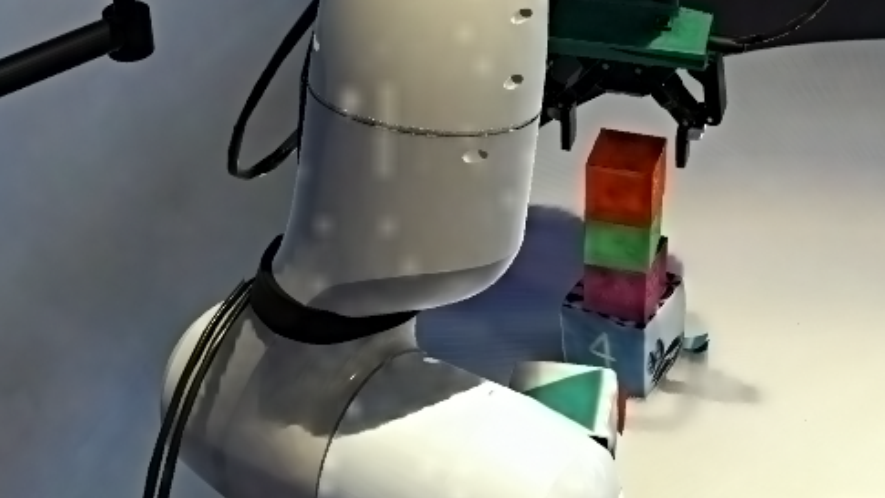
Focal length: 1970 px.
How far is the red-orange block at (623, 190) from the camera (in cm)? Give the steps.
Physical size ≈ 7.4 cm
Edge pixels: (618, 224), (632, 133)
Apparent size = √((632 − 618)² + (224 − 133)²) = 92 px
Distance from the camera = focal length × physical size / apparent size = 1970 × 7.4 / 92 = 158.5 cm
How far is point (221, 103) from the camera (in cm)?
236.1
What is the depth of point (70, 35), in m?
1.288
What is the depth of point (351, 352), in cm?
95.5
